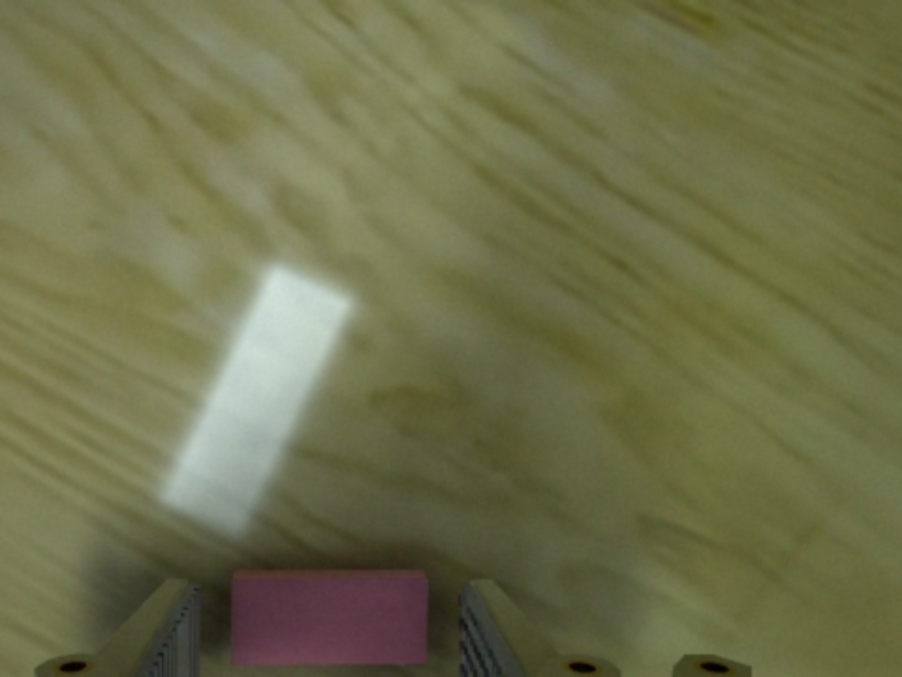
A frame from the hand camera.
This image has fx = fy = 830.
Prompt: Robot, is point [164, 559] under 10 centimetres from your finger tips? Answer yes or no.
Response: yes

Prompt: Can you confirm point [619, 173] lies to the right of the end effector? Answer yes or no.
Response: yes

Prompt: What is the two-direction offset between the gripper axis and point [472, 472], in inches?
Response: 1.4 right / 1.3 up

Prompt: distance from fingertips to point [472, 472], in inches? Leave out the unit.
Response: 1.9

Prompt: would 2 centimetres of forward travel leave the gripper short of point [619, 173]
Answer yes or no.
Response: no

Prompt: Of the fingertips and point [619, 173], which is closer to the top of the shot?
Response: point [619, 173]

